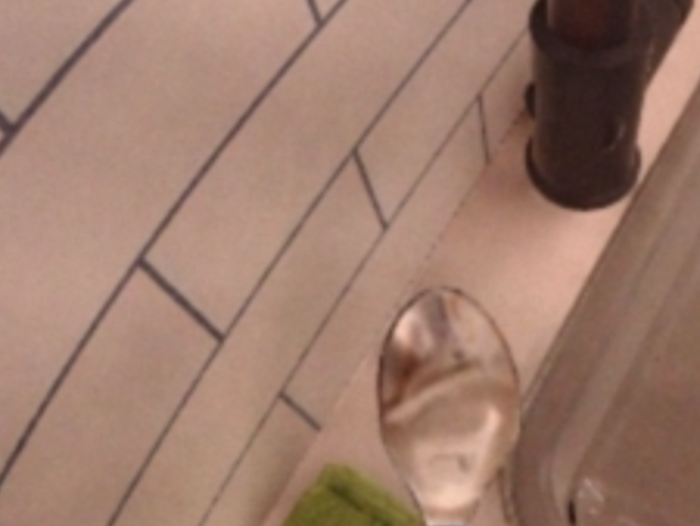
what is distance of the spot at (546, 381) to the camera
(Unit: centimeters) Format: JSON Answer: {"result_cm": 20.7}
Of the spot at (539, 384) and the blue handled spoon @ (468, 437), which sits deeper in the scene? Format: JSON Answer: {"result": "spot at (539, 384)"}
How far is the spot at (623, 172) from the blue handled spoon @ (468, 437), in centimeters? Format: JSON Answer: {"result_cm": 10.6}
